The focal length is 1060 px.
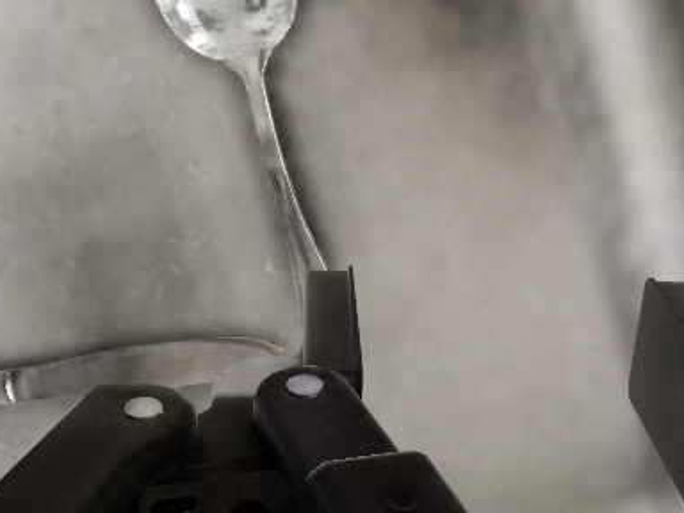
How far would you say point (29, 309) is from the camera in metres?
0.354

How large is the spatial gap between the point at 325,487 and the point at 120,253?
0.259m

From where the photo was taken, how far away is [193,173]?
0.336 m

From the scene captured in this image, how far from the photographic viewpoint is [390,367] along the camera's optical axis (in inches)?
13.92

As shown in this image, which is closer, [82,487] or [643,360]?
[82,487]

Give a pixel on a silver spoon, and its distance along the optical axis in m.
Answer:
[252,47], 0.317 m

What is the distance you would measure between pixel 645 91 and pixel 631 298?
69mm

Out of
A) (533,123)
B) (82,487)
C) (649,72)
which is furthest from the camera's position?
(533,123)

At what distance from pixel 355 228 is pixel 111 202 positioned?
0.080 m

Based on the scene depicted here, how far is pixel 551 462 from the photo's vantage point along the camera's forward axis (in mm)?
361

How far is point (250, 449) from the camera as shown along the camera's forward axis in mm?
120

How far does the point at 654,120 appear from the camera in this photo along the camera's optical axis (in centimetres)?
30.9

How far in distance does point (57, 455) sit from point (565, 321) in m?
0.257

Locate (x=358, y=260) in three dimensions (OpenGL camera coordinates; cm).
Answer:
(0.5, -0.1, -34.2)

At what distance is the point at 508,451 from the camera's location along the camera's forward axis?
361 mm

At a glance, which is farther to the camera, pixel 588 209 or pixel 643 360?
pixel 588 209

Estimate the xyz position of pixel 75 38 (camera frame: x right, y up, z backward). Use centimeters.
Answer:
(-8.2, 6.7, -32.4)

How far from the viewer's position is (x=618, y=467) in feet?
1.180
